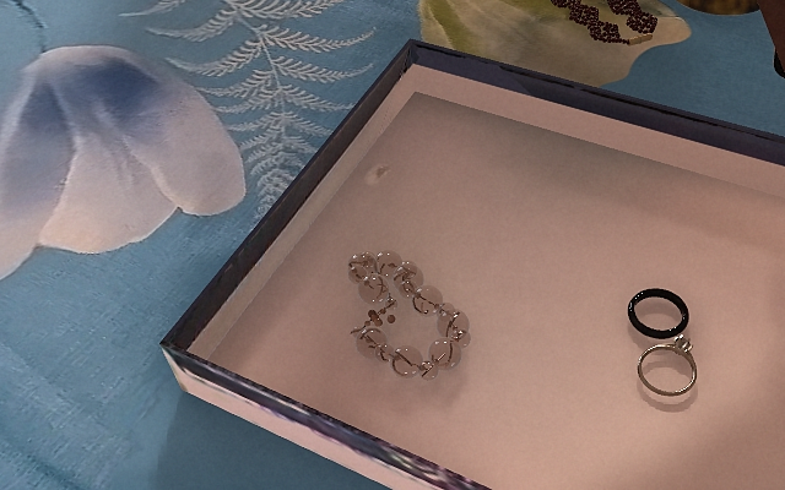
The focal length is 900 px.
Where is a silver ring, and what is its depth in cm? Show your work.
Pixel: (685, 344)
Opposite edges: (641, 381), (694, 359)
Apparent span = sqrt((694 - 641)^2 + (381 - 359)^2) = 57 px
Physical span: about 2.1 cm
Depth = focal length * physical span / apparent span = 900 * 2.1 / 57 = 33.2 cm
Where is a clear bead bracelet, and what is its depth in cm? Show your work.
Pixel: (373, 289)
Opposite edges: (347, 268), (448, 369)
Apparent span = sqrt((448 - 347)^2 + (369 - 268)^2) = 143 px
Physical span: about 5.5 cm
Depth = focal length * physical span / apparent span = 900 * 5.5 / 143 = 34.6 cm
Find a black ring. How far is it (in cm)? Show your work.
Pixel: (634, 322)
Opposite edges: (628, 313), (689, 313)
Apparent span = 689 - 628 = 61 px
Physical span: about 2.2 cm
Depth = focal length * physical span / apparent span = 900 * 2.2 / 61 = 32.5 cm
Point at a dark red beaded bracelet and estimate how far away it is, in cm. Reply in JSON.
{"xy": [635, 26], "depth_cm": 45.3}
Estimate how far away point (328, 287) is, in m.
0.36
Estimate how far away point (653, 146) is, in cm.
38.7
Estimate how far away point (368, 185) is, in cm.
39.6
